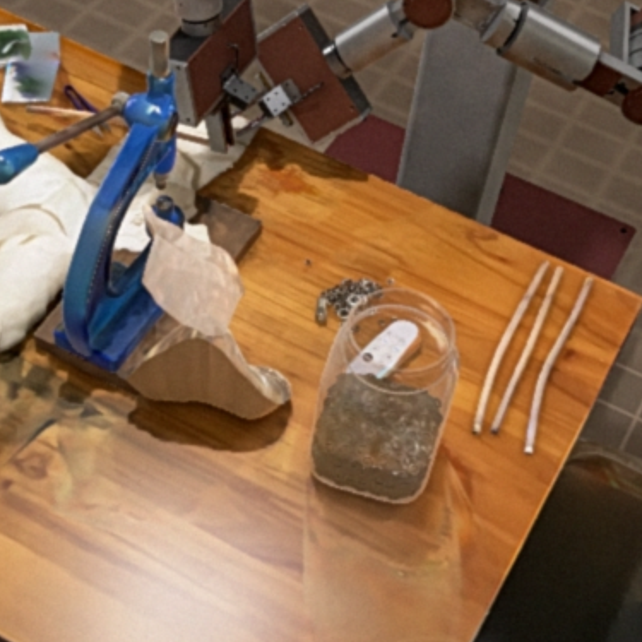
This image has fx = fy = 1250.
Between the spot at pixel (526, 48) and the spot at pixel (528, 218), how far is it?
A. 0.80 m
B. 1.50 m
A
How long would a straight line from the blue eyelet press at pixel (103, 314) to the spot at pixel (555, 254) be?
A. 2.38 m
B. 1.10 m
B
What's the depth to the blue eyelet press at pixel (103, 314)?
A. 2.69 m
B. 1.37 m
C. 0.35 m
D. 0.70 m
B
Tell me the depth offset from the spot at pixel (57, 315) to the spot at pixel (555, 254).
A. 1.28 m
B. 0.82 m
B
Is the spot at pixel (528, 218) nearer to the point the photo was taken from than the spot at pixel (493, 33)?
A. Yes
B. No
B
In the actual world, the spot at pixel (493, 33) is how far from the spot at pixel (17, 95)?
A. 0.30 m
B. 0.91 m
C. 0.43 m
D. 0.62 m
D
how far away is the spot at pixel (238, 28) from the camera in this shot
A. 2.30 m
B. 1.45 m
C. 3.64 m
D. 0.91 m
B
